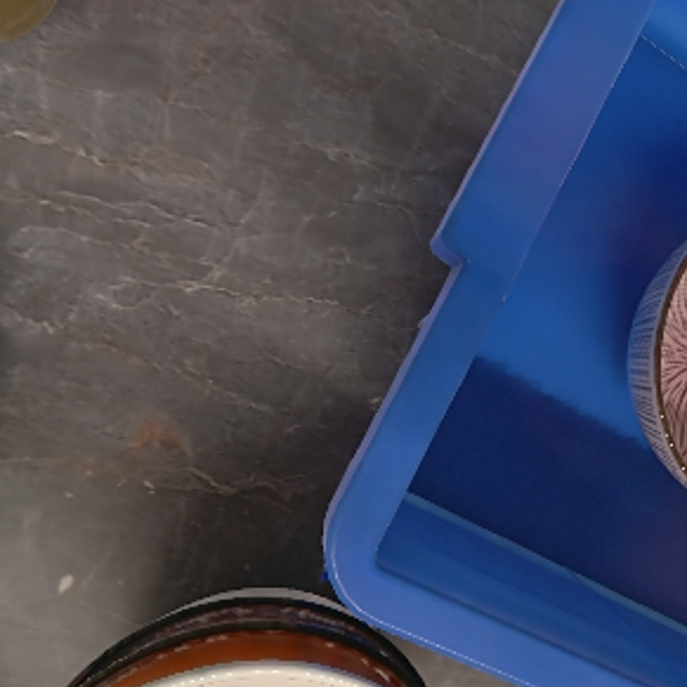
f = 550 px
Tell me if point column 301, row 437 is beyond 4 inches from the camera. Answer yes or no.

Yes

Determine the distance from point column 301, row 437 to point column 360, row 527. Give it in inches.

Looks like 4.0 inches.

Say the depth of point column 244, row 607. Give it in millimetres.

Its depth is about 158 millimetres.

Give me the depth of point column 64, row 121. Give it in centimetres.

21.7 centimetres from the camera.

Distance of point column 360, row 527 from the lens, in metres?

0.116 metres, roughly.

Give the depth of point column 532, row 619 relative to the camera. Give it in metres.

0.126 metres or so.

